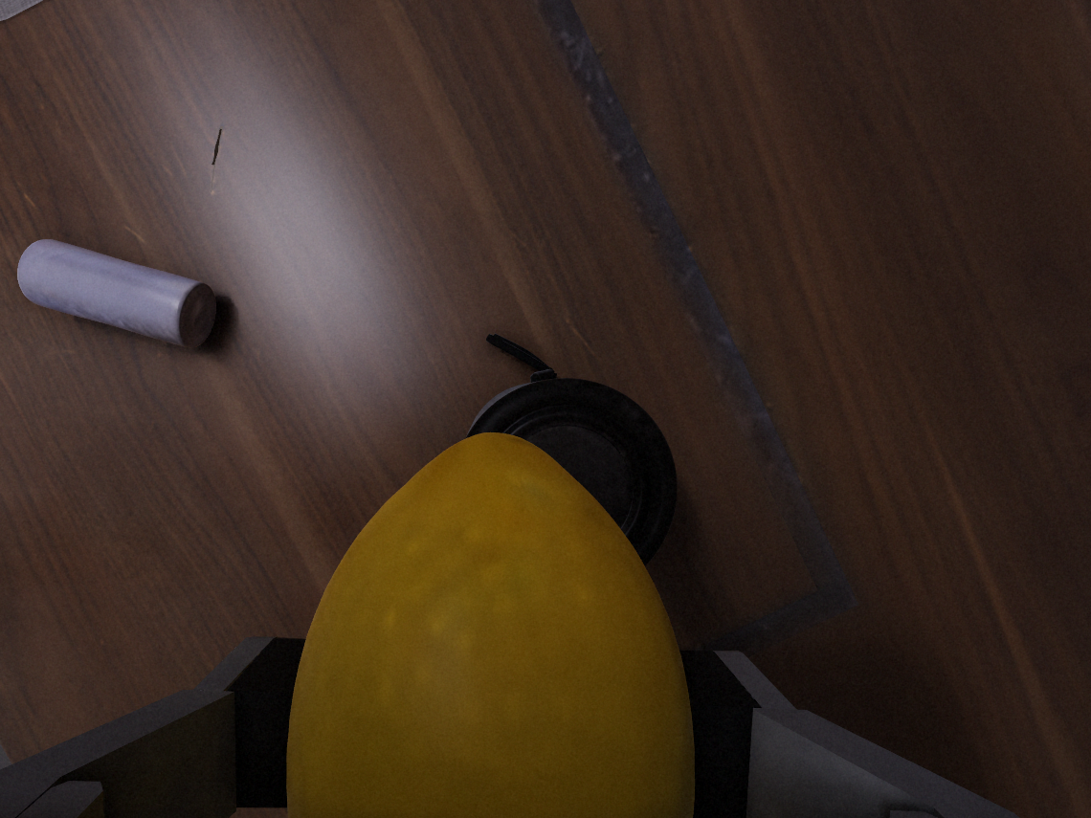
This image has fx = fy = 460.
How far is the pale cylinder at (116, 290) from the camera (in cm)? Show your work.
True span ≈ 3.3 cm
Edges: (107, 324), (125, 261)
Apparent span = √((125 - 107)² + (324 - 261)²) = 66 px
Depth = focal length · true span / apparent span = 460 · 3.3 / 66 = 23.0 cm
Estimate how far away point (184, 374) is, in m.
0.260
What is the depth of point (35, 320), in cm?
25.8
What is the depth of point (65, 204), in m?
0.254
